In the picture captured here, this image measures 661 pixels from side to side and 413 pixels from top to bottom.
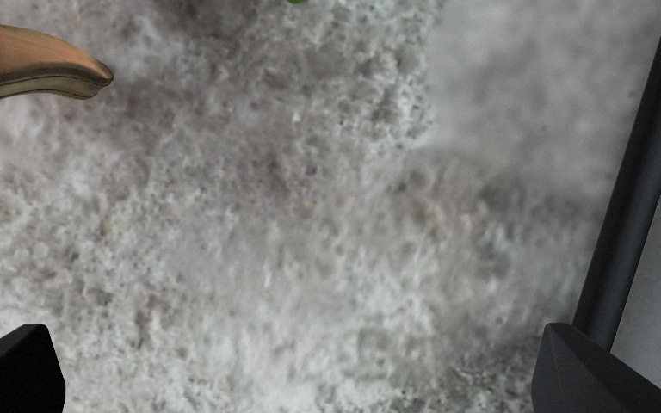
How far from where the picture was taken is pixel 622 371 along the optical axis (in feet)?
0.243

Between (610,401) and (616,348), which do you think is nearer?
(610,401)

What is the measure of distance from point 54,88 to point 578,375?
552 mm

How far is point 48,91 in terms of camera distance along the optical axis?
1.793ft

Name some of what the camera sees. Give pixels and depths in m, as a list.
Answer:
- light wooden round top stool (72, 70): 0.547 m

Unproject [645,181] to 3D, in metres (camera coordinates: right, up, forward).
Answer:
(0.279, 0.022, 0.580)

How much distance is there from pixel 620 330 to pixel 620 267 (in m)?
0.062

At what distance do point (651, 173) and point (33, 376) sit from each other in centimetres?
59.0

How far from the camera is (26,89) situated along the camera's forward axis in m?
0.485

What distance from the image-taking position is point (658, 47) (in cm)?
60.4

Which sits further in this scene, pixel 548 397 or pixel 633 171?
pixel 633 171

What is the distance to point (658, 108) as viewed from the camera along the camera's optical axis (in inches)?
22.81

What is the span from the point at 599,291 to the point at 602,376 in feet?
1.885

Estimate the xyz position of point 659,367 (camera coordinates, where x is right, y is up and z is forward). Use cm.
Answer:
(25.8, -12.7, 51.4)

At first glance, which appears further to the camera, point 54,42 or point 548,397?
point 54,42

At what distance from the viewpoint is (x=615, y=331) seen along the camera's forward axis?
0.590 metres

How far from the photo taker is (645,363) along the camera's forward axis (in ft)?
1.712

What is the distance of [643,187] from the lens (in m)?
0.581
